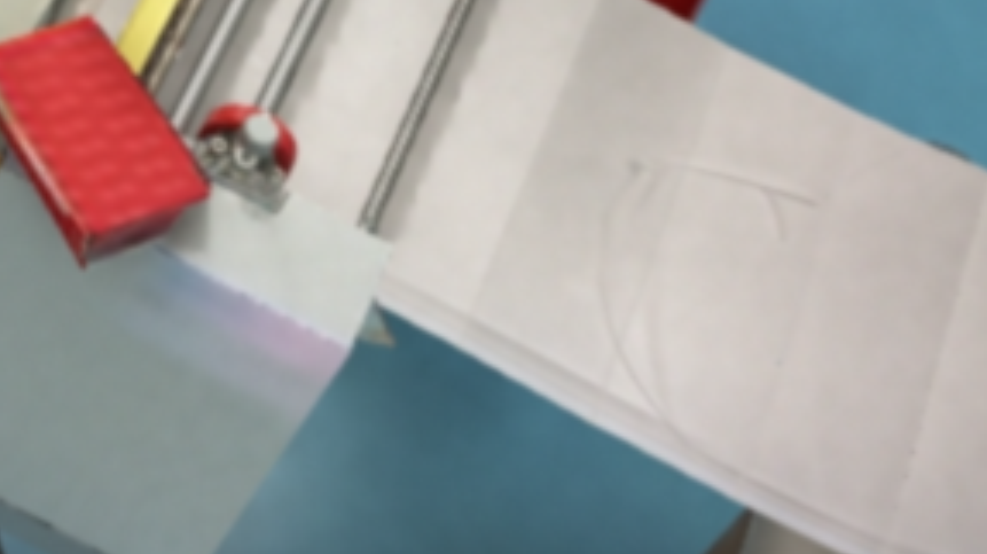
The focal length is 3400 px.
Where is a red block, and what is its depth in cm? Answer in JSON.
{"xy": [67, 101], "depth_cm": 159.4}
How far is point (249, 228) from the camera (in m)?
1.618
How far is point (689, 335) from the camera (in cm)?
176.6
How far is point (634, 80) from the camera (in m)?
1.857
